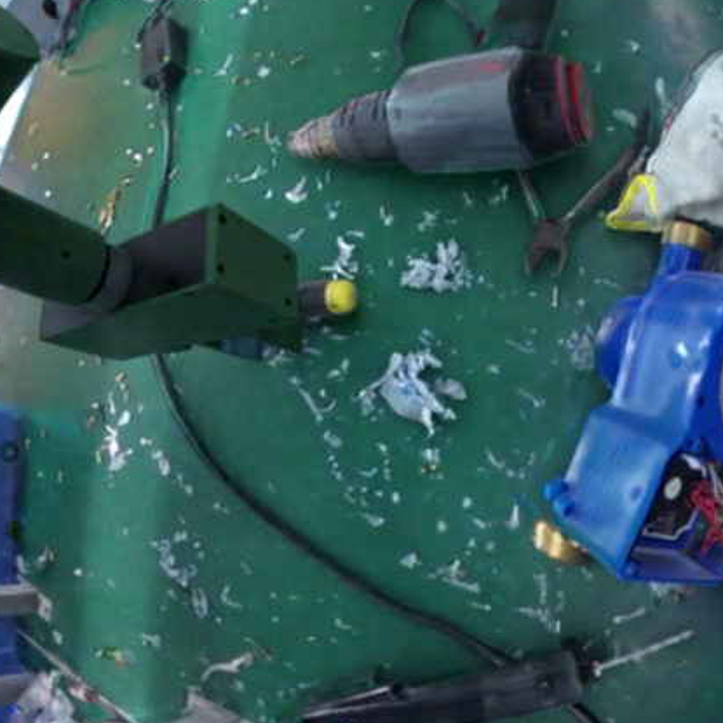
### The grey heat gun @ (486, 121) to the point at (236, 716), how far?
About 486 mm

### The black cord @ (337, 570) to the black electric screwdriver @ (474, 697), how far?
About 135 mm

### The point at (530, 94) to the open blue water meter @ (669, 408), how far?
About 197 mm

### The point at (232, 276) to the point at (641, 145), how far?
About 288 mm

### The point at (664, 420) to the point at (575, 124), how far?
About 185 mm

